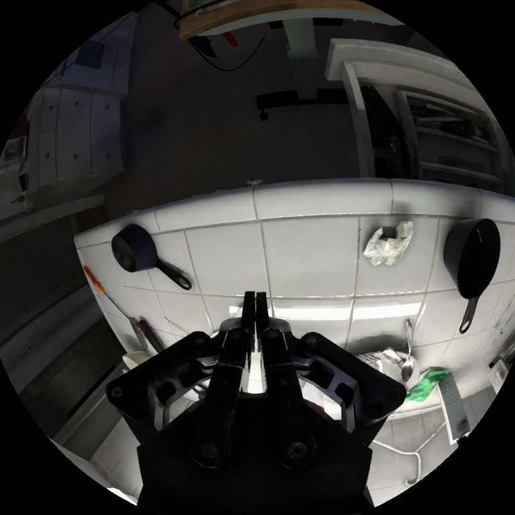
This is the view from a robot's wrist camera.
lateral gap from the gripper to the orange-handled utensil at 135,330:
31.1cm to the left
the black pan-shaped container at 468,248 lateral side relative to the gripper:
Right
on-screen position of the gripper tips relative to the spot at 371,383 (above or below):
Above
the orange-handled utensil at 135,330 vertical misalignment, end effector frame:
24.3cm down
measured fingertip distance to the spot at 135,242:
22.7cm
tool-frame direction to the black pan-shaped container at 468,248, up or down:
Up
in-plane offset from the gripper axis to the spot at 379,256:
13.8cm to the right; 1.2cm up
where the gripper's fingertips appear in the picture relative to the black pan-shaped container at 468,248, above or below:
Below
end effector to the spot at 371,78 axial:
21.2cm
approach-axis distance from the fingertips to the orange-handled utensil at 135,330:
18.1cm
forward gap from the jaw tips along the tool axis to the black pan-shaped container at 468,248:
1.6cm
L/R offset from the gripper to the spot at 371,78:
22.4cm to the right
